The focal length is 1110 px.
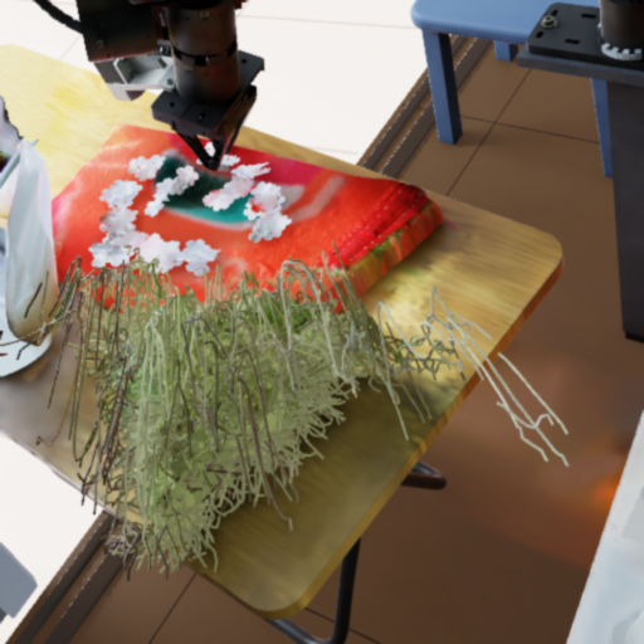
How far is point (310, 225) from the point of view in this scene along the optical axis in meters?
1.01

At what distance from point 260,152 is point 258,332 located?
306mm

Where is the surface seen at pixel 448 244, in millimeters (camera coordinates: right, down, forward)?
(111, -68, 971)

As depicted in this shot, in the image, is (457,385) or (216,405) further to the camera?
(457,385)

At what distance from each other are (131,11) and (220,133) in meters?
0.14

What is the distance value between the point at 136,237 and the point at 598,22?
1.607 ft

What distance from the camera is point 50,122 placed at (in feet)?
4.06

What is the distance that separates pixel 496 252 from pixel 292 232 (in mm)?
186

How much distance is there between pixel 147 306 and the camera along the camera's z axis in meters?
0.87

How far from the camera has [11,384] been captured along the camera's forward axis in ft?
3.26

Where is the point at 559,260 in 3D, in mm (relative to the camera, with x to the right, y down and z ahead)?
(199, -51, 929)

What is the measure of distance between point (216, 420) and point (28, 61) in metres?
0.72

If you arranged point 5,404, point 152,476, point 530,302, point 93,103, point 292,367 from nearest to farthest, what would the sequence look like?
point 152,476 → point 292,367 → point 530,302 → point 5,404 → point 93,103

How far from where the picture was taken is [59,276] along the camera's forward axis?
3.466 feet

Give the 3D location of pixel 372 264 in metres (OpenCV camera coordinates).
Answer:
(0.044, -0.049, 0.953)

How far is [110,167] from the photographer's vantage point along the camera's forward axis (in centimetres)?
113.0

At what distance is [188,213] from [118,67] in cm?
15.0

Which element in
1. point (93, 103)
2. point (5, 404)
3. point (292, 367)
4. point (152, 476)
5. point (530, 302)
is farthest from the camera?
point (93, 103)

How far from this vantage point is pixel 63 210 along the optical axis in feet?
3.62

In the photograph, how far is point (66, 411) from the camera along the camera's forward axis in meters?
0.92

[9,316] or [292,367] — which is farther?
[9,316]

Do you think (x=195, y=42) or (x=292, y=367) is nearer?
(x=292, y=367)

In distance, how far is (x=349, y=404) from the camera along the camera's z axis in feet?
2.91
